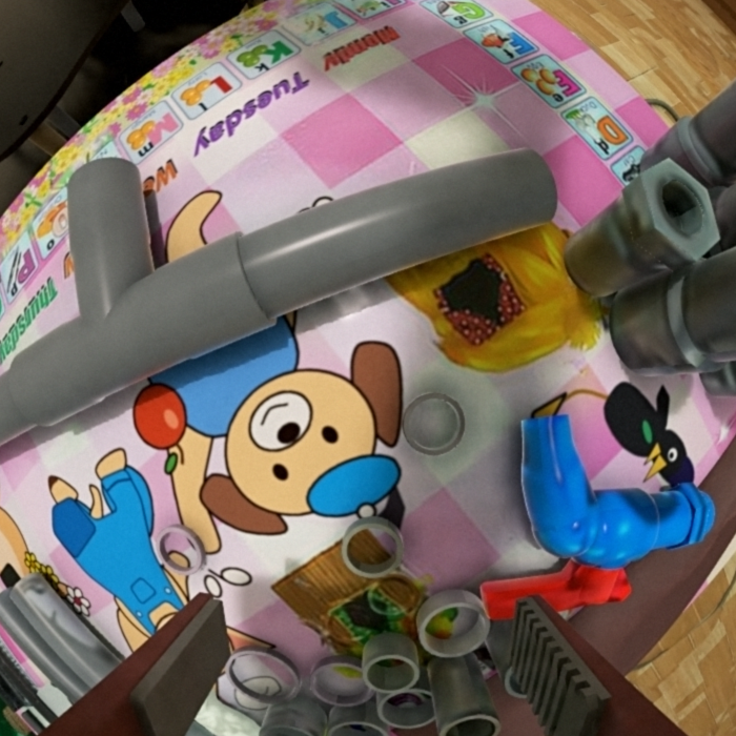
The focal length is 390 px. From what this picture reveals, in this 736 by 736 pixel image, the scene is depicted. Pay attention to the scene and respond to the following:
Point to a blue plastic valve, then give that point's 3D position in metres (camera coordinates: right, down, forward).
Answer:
(552, 483), at (0.064, 0.040, 0.123)

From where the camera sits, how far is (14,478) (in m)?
0.157

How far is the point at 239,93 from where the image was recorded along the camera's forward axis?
6.45 inches

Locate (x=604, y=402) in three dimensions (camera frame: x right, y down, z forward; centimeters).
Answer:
(10.3, 1.5, 15.0)

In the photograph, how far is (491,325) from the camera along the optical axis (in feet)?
0.504

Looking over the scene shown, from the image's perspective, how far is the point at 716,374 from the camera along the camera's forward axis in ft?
0.444

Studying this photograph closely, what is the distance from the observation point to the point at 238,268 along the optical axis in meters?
0.119

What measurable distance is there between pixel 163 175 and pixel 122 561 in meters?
0.193

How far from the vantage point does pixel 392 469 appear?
15.2 centimetres

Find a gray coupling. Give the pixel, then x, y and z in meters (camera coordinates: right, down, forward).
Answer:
[637, 224], at (0.084, -0.045, 0.097)

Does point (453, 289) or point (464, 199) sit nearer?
point (464, 199)

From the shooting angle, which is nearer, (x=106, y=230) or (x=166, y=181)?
(x=106, y=230)

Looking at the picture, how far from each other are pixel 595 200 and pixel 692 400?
110 mm

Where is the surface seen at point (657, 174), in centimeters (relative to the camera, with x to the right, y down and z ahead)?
(9.0, -6.1, 8.9)

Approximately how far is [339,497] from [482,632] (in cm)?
8.6

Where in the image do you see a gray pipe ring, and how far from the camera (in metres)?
(364, 523), 0.143 metres

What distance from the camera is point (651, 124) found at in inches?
6.17

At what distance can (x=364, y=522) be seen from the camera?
144 mm

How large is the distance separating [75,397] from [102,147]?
14.7cm
